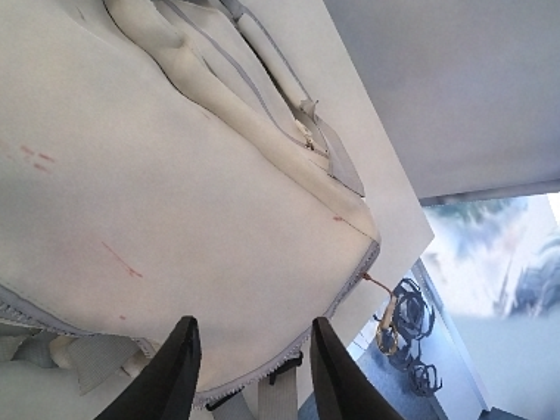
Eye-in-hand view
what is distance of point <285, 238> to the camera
About 24.4cm from the camera.
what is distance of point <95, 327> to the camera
About 17.0cm from the camera.
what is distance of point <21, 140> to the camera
About 14.8cm from the camera.
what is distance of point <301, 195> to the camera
About 27.6cm from the camera.
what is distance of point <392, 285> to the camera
About 51.9cm from the camera.
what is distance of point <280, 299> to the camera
About 23.8cm from the camera.
